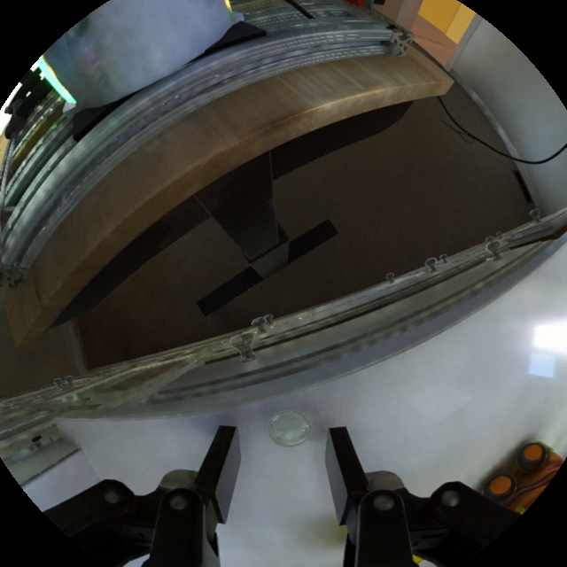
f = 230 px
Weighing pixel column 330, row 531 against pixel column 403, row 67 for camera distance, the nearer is pixel column 330, row 531.
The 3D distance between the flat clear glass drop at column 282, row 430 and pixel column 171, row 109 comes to 0.21m.
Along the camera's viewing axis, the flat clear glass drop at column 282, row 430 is 0.08m out.
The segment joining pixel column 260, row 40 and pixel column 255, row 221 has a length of 0.23m.
